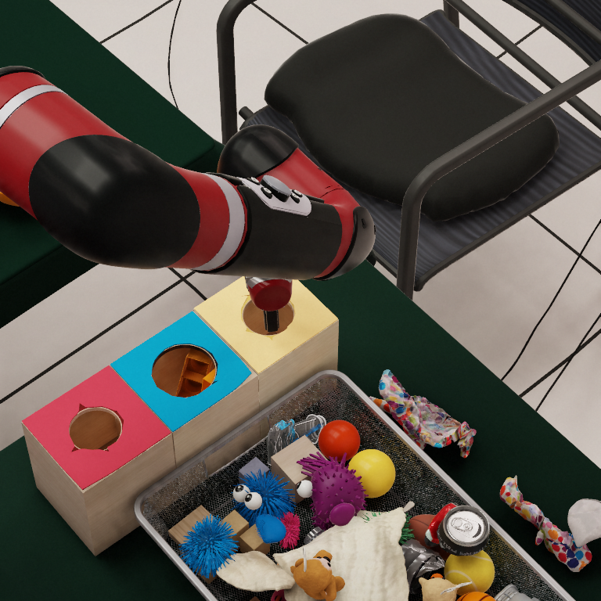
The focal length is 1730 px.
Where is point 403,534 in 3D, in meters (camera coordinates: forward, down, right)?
(2.070, 0.281, 0.123)

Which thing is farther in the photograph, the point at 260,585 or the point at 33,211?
the point at 260,585

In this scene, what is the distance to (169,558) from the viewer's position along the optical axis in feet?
6.872

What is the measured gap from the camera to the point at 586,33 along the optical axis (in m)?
2.832

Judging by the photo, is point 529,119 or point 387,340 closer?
point 387,340

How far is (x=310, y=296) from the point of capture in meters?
2.143

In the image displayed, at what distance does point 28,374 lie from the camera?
3150mm

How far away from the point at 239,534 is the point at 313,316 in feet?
0.924

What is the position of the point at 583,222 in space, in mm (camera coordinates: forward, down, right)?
(3366, -152, 552)

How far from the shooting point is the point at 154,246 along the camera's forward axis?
4.776 feet

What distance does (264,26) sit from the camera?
369.3 centimetres

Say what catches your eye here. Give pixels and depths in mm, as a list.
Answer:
- mesh bin (167, 550): 2012 mm
- blue spiky toy (270, 499): 2077 mm
- wooden box (184, 419): 2035 mm
- purple spiky toy (329, 491): 2062 mm
- magenta spiky ball (294, 522): 2076 mm
- blue spiky ball (211, 546): 2011 mm

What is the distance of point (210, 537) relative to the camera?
6.620ft

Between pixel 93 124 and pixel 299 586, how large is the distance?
2.387 feet

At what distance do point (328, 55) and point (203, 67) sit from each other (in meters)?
0.731

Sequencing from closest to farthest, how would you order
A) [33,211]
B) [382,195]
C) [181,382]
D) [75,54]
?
[33,211], [181,382], [75,54], [382,195]

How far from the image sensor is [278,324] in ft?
6.778

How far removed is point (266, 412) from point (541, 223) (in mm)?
1368
